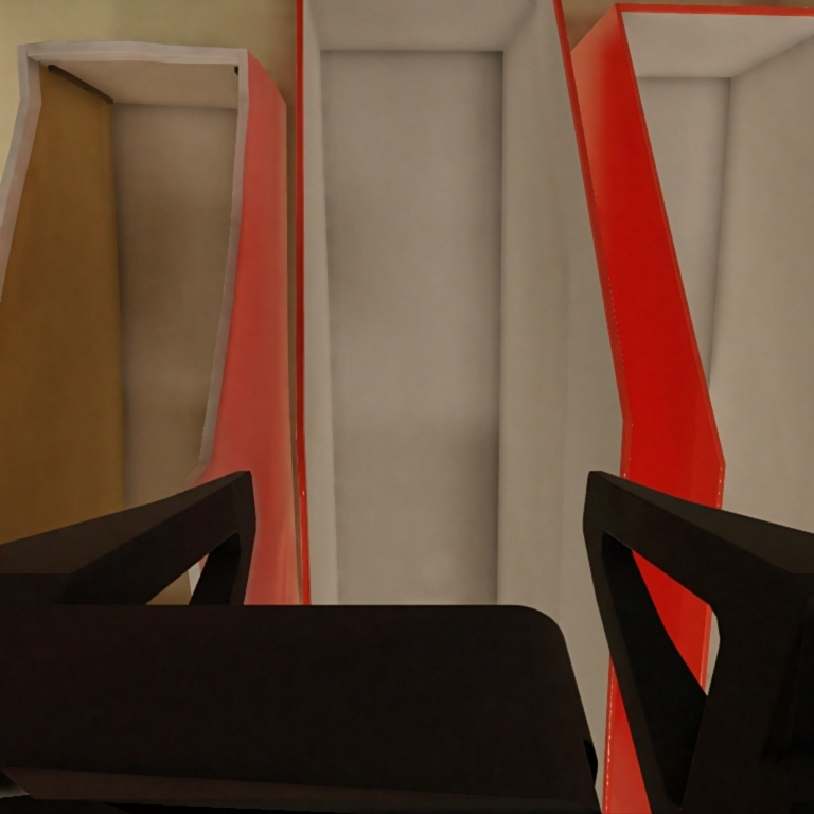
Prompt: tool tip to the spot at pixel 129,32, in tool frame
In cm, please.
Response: left 16.8 centimetres, then up 9.9 centimetres, then forward 36.2 centimetres

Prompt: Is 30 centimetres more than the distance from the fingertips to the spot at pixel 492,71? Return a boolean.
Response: false

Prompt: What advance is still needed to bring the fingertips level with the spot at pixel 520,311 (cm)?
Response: 26.8 centimetres

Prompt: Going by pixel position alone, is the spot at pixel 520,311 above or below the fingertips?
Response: above

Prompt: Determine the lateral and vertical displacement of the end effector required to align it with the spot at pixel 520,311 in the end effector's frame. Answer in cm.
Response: right 6.1 centimetres, then down 4.4 centimetres

